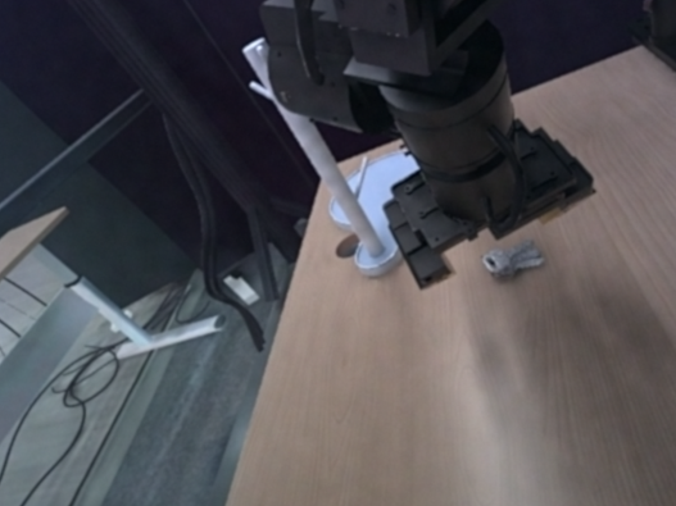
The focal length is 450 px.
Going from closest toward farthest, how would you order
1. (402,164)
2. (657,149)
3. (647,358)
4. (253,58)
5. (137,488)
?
(647,358) < (253,58) < (657,149) < (402,164) < (137,488)

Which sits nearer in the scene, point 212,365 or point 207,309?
point 212,365

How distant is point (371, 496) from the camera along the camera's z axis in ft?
1.08

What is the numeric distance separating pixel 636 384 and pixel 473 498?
0.14m

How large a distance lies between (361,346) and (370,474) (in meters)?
0.13

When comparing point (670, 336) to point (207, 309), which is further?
point (207, 309)

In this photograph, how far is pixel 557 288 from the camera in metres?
0.38

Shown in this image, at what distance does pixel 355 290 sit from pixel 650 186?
32.3cm

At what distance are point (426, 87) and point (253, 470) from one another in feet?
1.17

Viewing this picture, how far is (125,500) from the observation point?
4.390ft

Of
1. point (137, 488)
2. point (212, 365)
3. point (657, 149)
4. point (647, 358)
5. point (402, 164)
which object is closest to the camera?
point (647, 358)

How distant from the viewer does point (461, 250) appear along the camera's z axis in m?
0.48

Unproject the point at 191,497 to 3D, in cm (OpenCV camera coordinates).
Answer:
(-37.7, 64.5, 122.2)

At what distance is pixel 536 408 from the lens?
0.31 metres

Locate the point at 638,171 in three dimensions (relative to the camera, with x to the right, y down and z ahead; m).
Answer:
(0.310, -0.085, 0.430)

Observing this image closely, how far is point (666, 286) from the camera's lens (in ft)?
1.07

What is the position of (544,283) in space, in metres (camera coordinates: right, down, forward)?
(0.189, 0.028, 0.388)

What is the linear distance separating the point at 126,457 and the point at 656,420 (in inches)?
61.73

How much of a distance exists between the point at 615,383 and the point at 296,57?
297 mm

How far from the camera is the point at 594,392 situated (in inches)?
11.76

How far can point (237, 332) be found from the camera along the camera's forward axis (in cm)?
167.1

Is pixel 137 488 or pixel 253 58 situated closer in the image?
pixel 253 58

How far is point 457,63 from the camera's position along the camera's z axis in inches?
7.21
